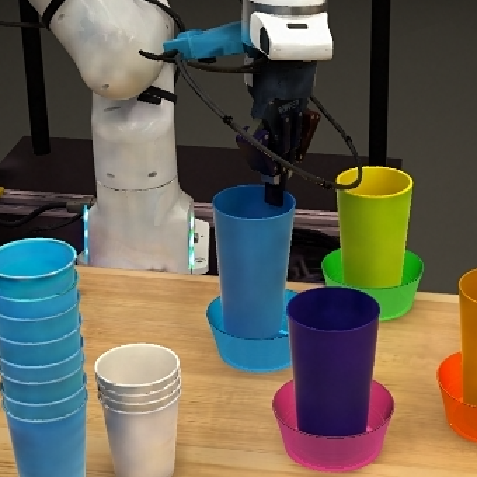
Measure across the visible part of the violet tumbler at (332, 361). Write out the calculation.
Real size: about 7.7 cm
Endpoints: (292, 361), (374, 361)
Apparent size = 374 - 292 = 82 px
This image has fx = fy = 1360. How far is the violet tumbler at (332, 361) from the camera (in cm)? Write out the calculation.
Distance = focal length * real size / apparent size = 1360 * 7.7 / 82 = 127.7 cm
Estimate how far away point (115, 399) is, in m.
1.235
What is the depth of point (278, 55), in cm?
132.4
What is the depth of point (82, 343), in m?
1.186
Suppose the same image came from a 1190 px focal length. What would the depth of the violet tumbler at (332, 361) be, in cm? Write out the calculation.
Distance = focal length * real size / apparent size = 1190 * 7.7 / 82 = 111.7 cm
